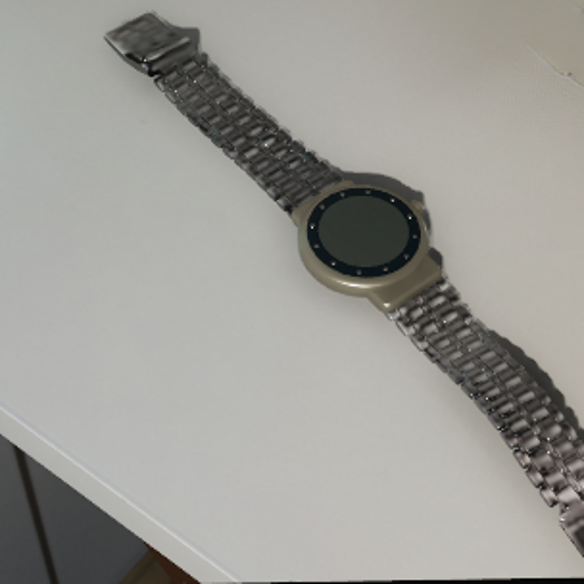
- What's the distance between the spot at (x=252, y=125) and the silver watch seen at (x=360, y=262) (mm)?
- Looks like 60 millimetres.
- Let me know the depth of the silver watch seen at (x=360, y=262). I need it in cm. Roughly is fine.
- Maybe 35 centimetres.
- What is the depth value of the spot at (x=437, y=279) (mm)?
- Approximately 348 millimetres.
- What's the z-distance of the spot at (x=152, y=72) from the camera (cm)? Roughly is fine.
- Somewhere near 39 centimetres.
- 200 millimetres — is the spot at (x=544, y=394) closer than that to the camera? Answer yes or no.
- No
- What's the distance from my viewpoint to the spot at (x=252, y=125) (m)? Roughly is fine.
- The camera is 0.38 metres from the spot at (x=252, y=125).
